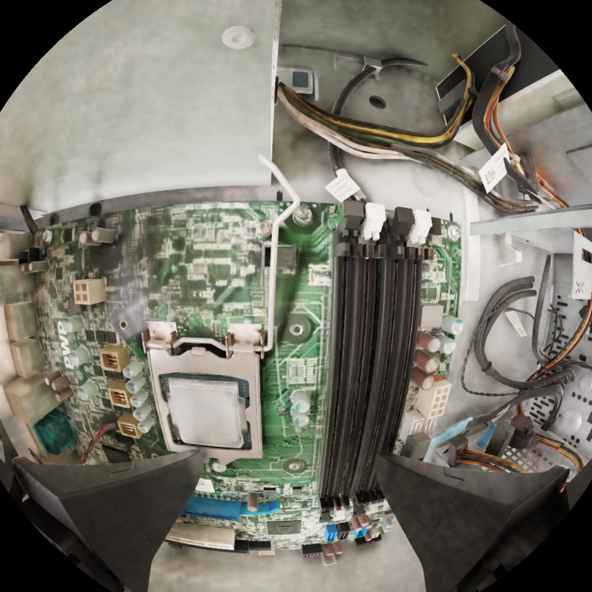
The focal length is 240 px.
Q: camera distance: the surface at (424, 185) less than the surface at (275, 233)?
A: nope
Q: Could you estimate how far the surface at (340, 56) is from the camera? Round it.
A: around 0.09 meters
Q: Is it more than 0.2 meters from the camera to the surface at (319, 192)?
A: nope
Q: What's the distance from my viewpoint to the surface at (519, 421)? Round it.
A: around 0.11 meters
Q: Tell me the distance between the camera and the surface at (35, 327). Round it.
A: around 0.08 meters
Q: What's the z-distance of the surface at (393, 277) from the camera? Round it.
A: around 0.09 meters
